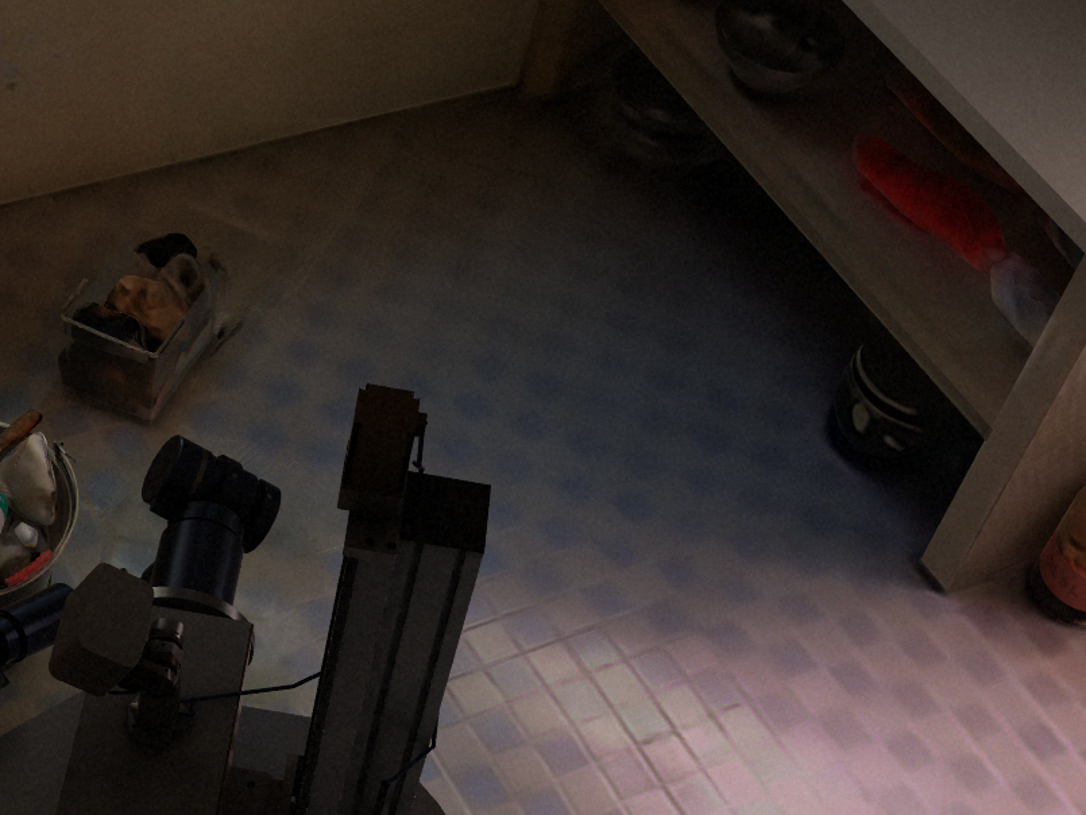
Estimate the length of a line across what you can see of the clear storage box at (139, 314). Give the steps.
True span ≈ 30.9 cm
Endpoints: (99, 407), (171, 241)
Span in the image = sqrt((171 - 99)^2 + (407 - 241)^2) = 181 px
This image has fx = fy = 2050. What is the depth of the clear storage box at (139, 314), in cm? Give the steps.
Distance from the camera = focal length * true span / span in the image = 2050 * 30.9 / 181 = 350.0 cm
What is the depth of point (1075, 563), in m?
3.397
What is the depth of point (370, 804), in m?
2.235
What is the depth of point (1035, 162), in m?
2.991
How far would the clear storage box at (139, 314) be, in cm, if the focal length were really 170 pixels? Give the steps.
Distance from the camera = focal length * true span / span in the image = 170 * 30.9 / 181 = 29.0 cm
